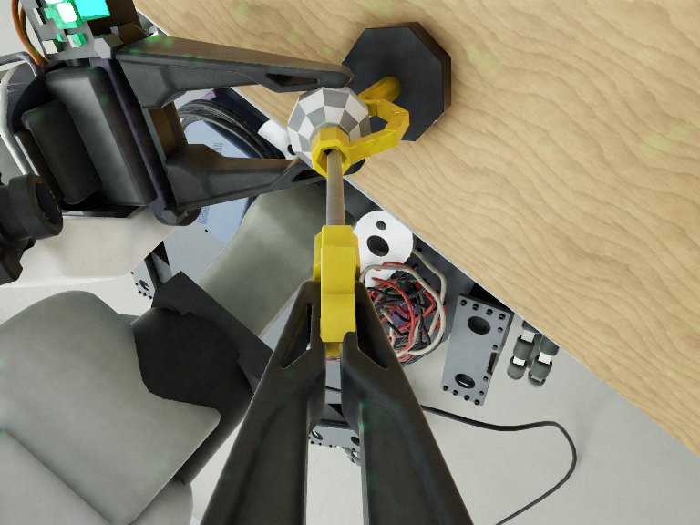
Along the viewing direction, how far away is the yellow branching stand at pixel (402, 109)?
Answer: approx. 16.5 cm
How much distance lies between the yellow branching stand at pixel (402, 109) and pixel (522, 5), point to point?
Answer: approx. 5.6 cm
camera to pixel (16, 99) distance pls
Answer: approx. 16.3 cm
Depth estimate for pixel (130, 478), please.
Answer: approx. 29.3 cm
